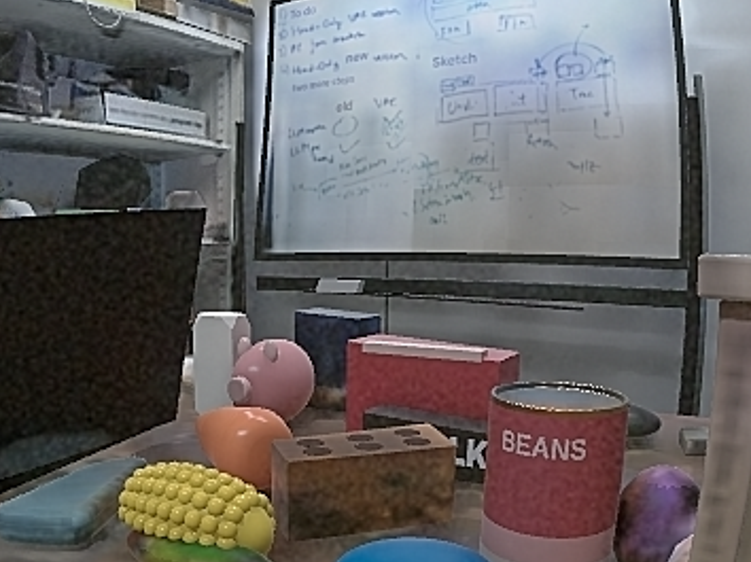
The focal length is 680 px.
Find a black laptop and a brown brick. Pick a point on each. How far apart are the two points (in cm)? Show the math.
Black laptop: pixel (35, 353), depth ≈ 42.7 cm
Brown brick: pixel (372, 461), depth ≈ 39.5 cm
Gap in the image plane ≈ 22.6 cm
Depth gap = 42.7 − 39.5 = 3.2 cm
Straight-line distance = √(gap in the image plane² + depth gap²) = √(22.6² + 3.2²) = 22.8 cm
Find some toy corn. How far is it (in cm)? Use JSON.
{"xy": [228, 554], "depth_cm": 31.4}
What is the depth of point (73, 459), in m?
0.535
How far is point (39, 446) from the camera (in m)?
0.460
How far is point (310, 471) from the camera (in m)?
0.386
